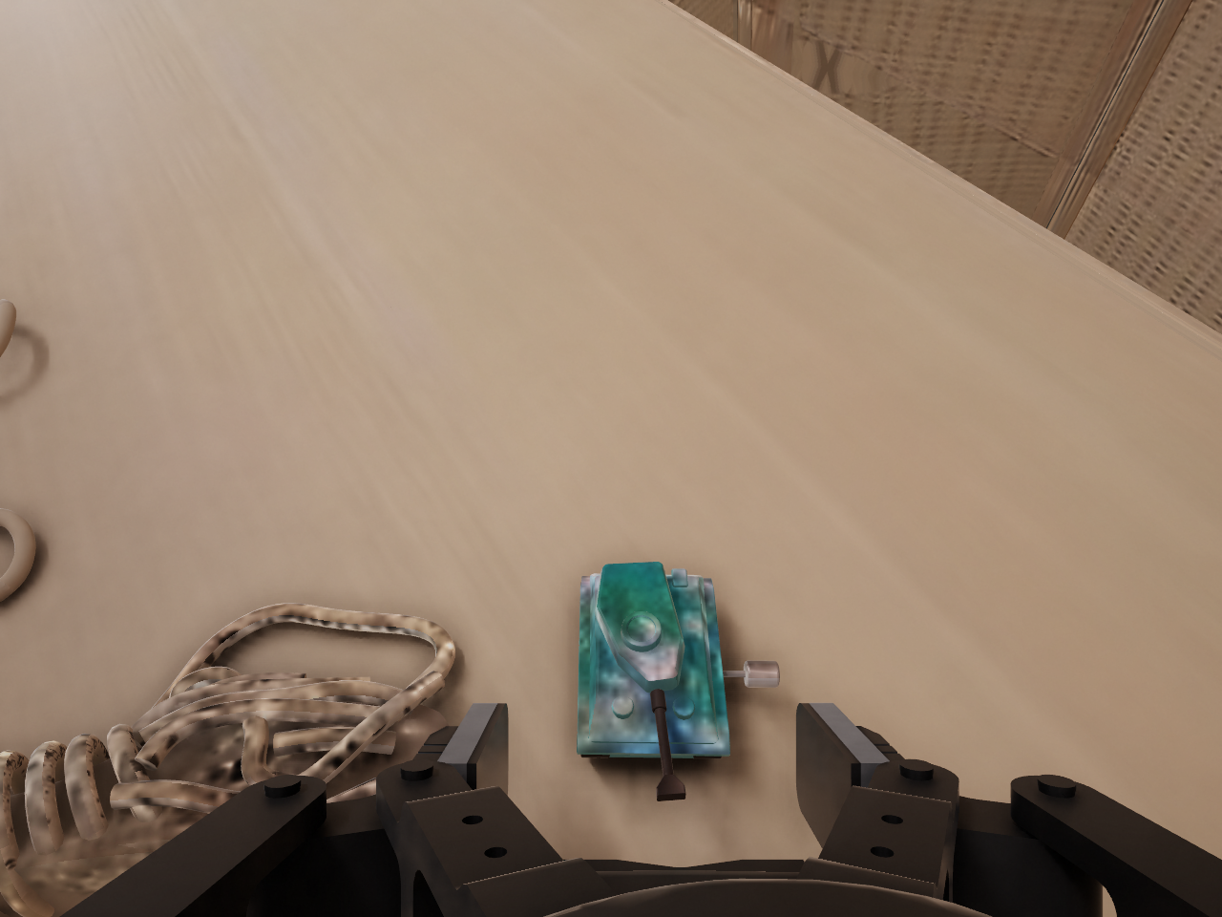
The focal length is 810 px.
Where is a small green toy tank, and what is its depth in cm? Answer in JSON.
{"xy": [672, 708], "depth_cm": 18.4}
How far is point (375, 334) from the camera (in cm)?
29.6
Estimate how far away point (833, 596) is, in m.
0.225
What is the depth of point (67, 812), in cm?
16.4
